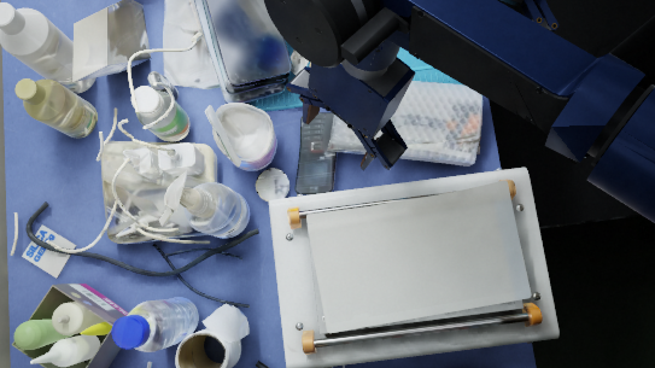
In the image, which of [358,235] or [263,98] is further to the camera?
[263,98]

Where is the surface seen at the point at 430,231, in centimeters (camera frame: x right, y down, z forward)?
(10.4, 4.8, 58.1)

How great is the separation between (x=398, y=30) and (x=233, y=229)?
0.42 meters

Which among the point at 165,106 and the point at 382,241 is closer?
the point at 382,241

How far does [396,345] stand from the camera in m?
0.59

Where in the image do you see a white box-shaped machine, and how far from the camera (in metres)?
[298, 340], 0.590 metres

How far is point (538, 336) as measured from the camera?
584 millimetres

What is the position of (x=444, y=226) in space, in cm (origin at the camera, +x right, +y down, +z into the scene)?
(11.9, 4.3, 58.2)

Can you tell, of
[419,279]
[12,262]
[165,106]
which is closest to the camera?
[419,279]

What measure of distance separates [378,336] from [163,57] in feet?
1.48

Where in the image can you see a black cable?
(199, 258)

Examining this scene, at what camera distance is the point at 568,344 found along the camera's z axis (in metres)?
1.40

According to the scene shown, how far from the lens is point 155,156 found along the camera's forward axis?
0.67m

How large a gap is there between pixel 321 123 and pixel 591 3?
2.416 ft

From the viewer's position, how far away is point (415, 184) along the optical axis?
61.6cm

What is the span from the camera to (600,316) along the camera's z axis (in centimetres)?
140.7

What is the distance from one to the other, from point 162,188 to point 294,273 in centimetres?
20.5

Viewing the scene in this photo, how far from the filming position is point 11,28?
1.918 feet

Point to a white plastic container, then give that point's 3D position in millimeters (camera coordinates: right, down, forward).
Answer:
(244, 127), at (-98, -67, 671)

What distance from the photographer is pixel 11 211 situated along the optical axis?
0.72 m
